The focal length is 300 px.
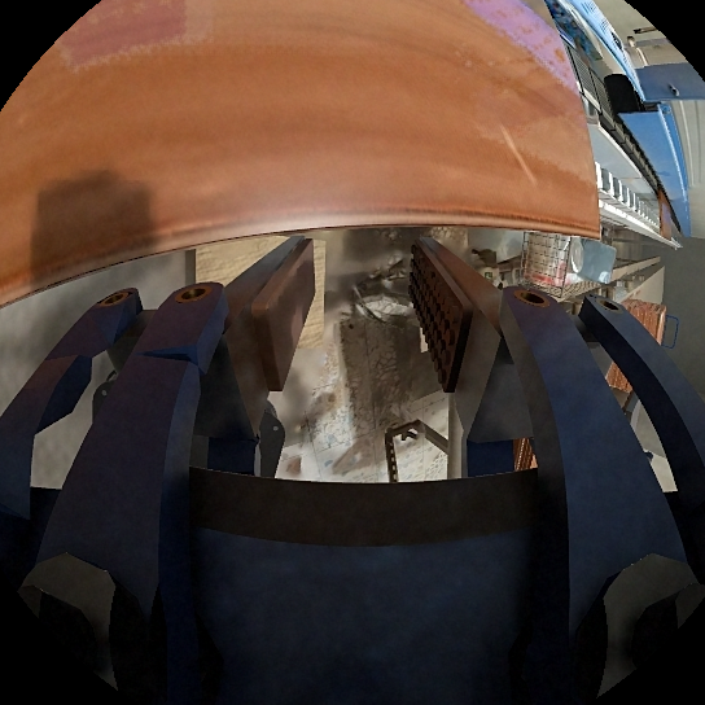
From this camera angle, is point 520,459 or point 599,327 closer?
point 599,327

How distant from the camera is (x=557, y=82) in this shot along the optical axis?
3.55 inches

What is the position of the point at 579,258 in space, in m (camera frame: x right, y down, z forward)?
(0.360, -0.145, 0.352)

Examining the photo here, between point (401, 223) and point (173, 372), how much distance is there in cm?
7.0

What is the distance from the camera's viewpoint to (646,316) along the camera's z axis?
74.3 centimetres

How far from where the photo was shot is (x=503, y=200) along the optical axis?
0.09 metres

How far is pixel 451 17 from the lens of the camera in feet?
0.19

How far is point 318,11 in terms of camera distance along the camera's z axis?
4.3 centimetres

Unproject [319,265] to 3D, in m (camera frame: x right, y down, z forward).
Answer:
(-0.087, -0.226, 0.739)

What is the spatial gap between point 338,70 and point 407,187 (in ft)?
0.13

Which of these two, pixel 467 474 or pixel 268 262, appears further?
pixel 268 262

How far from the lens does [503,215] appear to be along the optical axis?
3.61 inches

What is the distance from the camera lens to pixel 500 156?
8.4cm

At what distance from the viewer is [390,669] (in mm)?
9

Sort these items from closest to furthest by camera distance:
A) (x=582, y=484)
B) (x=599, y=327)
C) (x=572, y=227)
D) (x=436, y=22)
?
(x=582, y=484)
(x=599, y=327)
(x=436, y=22)
(x=572, y=227)

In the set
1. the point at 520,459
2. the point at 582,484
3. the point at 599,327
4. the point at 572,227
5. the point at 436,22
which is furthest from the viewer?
the point at 520,459

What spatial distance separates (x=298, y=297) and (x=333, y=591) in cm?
6.8

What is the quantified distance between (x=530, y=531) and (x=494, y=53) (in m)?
0.16

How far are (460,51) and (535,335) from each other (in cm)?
11.9

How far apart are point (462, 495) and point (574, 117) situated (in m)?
0.22

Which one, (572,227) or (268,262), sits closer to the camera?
(268,262)

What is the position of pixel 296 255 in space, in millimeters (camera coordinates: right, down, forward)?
(-15, -25, 74)

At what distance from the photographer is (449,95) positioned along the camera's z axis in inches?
2.70
